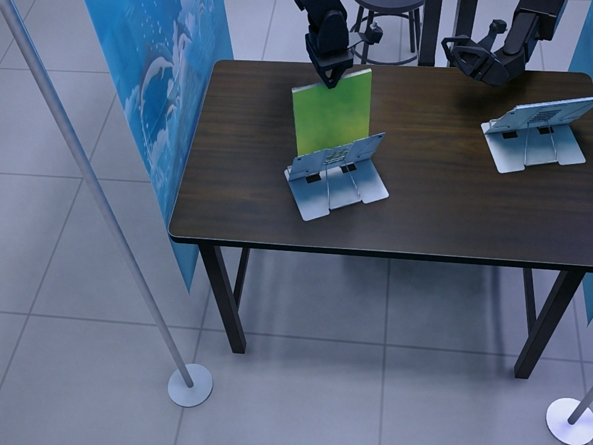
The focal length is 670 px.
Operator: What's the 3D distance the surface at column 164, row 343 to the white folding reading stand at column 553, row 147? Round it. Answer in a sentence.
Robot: Measured point to point, the surface at column 164, row 343 and the white folding reading stand at column 553, row 147 are 1.3 m apart.
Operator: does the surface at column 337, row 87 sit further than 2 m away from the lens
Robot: nope
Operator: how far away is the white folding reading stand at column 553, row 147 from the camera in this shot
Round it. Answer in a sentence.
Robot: In this image, the depth of the white folding reading stand at column 553, row 147 is roughly 1.6 m.
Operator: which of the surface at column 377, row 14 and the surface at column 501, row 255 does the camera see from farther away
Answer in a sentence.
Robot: Of the surface at column 377, row 14 and the surface at column 501, row 255, the one farther from the camera is the surface at column 377, row 14.
